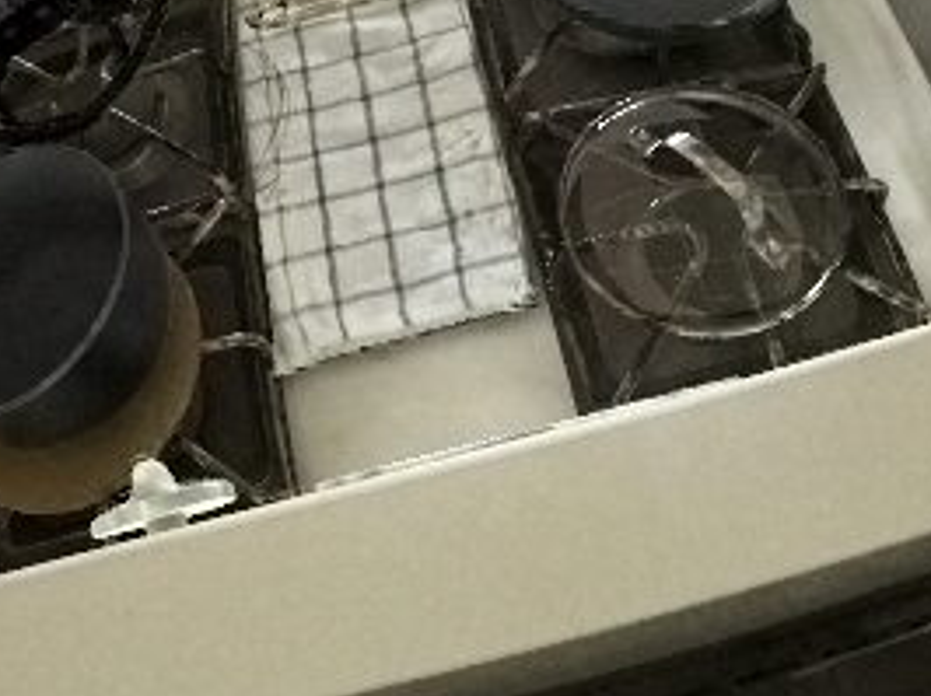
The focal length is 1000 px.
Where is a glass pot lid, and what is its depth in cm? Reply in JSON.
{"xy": [764, 201], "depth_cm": 55.2}
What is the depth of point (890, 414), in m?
0.289
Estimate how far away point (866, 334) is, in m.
0.609
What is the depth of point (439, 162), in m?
0.612
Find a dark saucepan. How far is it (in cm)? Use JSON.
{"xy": [40, 354], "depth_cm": 52.3}
